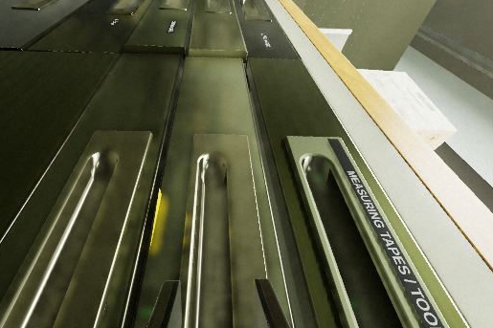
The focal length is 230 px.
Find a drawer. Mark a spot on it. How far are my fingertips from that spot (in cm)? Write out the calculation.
Where the fingertips would meet: at (215, 298), depth ~ 9.5 cm
Drawer: at (212, 13), depth ~ 45.4 cm
Forward = object depth - fingertip depth = 45.4 - 9.5 = 35.9 cm
Right of the fingertips ~ -0.6 cm
Down from the fingertips ~ -36.3 cm
Total distance = sqrt(forward**2 + right**2 + down**2) = sqrt(35.9**2 + (-0.6)**2 + (-36.3)**2) = 51.1 cm
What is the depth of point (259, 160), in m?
0.199
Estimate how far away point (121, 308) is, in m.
0.119
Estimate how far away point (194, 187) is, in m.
0.170
